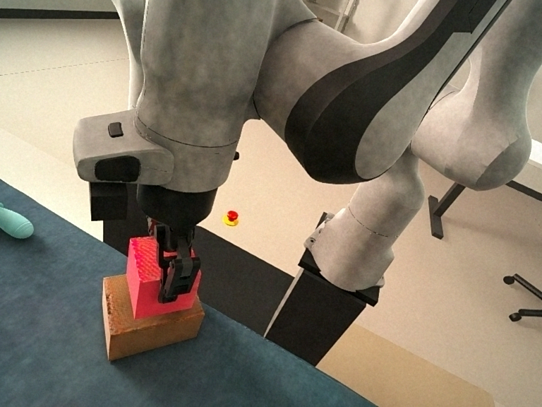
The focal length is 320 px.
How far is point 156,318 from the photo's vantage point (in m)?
0.407

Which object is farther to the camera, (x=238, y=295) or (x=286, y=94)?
(x=238, y=295)

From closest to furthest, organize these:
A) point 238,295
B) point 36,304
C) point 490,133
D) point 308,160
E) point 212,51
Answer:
point 212,51 → point 308,160 → point 490,133 → point 36,304 → point 238,295

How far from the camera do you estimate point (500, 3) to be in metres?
0.219

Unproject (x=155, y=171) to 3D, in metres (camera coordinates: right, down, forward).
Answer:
(-0.091, -0.025, 0.249)

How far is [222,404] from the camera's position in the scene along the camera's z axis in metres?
0.410

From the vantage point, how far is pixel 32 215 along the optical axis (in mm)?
539

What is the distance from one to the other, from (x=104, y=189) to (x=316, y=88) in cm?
17.2

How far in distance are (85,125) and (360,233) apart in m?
0.458

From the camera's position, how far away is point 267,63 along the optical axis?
24.6 cm

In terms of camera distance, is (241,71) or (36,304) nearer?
(241,71)

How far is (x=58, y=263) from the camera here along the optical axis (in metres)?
0.488

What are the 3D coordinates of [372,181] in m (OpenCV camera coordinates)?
(0.171, -0.036, 0.537)

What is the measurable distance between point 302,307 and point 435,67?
57.5cm

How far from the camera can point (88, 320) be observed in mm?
437

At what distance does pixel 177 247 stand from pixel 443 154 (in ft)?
1.222

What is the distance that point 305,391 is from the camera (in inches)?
18.00

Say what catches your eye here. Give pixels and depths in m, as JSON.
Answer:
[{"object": "teal hammer", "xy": [20, 228], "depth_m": 0.484}]
